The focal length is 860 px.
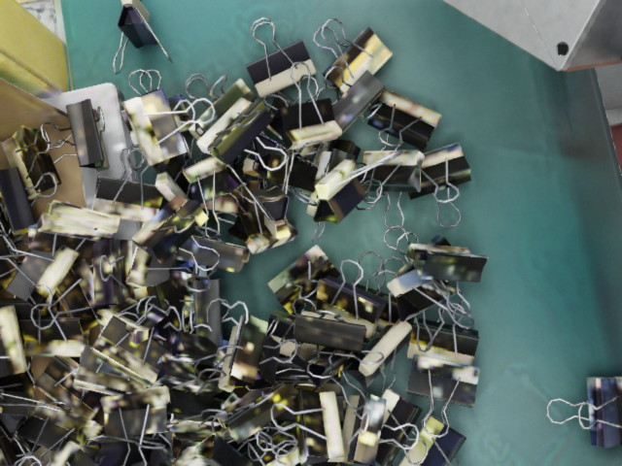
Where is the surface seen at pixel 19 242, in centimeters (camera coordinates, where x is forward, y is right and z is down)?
(55.7, -18.9, 0.6)

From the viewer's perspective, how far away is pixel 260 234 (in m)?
0.537

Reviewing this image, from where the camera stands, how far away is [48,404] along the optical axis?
52.4 cm

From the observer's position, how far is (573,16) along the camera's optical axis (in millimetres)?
332

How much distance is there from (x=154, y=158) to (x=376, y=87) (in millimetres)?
149

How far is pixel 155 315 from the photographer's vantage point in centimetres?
52.5

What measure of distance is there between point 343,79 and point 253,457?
246mm

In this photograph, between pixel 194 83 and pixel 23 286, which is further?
pixel 194 83

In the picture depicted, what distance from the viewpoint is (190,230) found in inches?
20.79

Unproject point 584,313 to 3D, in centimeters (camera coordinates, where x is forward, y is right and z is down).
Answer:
(54.6, 17.4, 5.1)

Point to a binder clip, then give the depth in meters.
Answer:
(331, 337), 0.505 meters

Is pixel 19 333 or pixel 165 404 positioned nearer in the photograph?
pixel 165 404

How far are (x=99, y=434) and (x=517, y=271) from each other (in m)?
0.278

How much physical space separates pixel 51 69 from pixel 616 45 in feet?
1.186

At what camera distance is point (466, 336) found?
0.532 meters

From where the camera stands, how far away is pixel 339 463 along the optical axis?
0.540 m

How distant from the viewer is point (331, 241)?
0.568 metres
